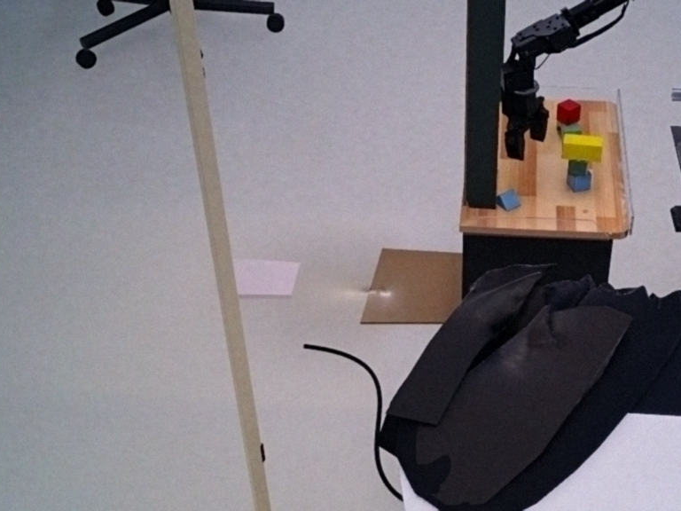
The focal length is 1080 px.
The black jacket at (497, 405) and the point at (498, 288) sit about 0.2 m from each other.
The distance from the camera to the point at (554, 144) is 1.8 m.
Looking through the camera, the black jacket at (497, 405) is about 1.3 m away.
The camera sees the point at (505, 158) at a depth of 1.8 m.
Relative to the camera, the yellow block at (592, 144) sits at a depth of 1.6 m.
